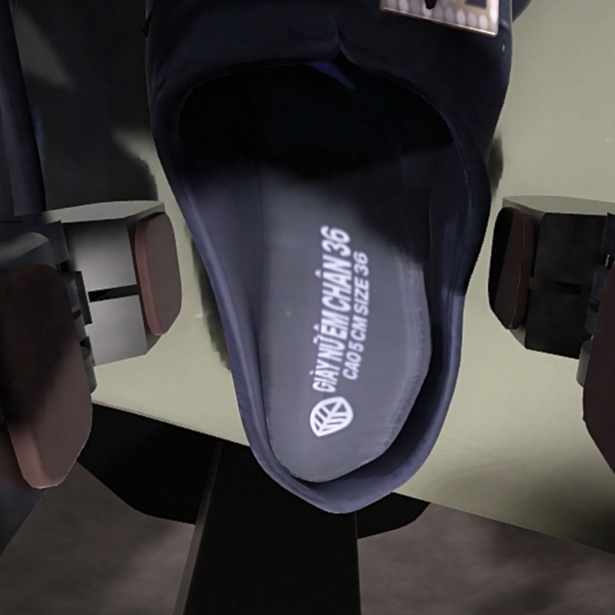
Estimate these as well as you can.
(1) Is the navy blue slipper seen at <324, 166> less than 7 centimetres out from the lens? (Y/N)
Solution: N
(2) How much distance separates the camera from the spot at pixel <321, 139> in centimetres? Digits only.
Solution: 14.2
(3) Can you estimate how far the navy blue slipper seen at <324, 166> is from the spot at pixel <260, 122> in centimetres? Digits only.
Solution: 2.3
(4) Estimate the camera's range to the spot at pixel <409, 153>. (Unit: centimetres) Digits only.
Solution: 13.8
(5) How much further from the camera does the spot at pixel <215, 137> appear to be than the spot at pixel <492, 74> in centimetres? Digits only.
Solution: 3.0
(6) Can you tell how far the spot at pixel <260, 122> is from the camera in centimetres? Digits only.
Solution: 14.4
(7) Which has the larger distance to the camera, the spot at pixel <333, 332> or the spot at pixel <319, 585>?
Solution: spot at pixel <319, 585>
